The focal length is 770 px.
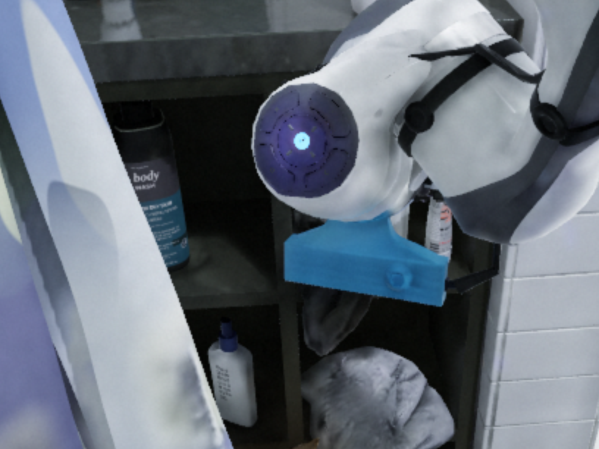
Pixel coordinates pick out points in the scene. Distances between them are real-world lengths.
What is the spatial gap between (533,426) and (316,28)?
1.798ft

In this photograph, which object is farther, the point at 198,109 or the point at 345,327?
the point at 198,109

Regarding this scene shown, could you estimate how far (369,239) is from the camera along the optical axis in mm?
617

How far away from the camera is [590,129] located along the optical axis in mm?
376

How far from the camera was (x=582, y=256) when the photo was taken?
78.8cm

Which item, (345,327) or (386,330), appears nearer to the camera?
(345,327)

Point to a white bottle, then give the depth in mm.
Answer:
(228, 385), 953 mm

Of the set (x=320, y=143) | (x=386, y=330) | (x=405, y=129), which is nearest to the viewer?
(x=320, y=143)

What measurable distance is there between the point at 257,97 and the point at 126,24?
0.24 meters

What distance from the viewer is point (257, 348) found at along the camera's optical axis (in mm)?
1112

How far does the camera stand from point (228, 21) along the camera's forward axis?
0.71 meters

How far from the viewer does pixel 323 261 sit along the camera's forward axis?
2.067ft

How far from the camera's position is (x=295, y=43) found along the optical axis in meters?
0.68

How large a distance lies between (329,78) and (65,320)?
0.22 meters

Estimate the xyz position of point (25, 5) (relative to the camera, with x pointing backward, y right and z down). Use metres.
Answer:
(-0.359, -0.127, -0.102)

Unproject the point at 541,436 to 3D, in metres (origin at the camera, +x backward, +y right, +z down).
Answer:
(-0.934, 0.292, 0.257)

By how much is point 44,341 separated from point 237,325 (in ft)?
2.23

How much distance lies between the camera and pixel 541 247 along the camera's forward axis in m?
0.78
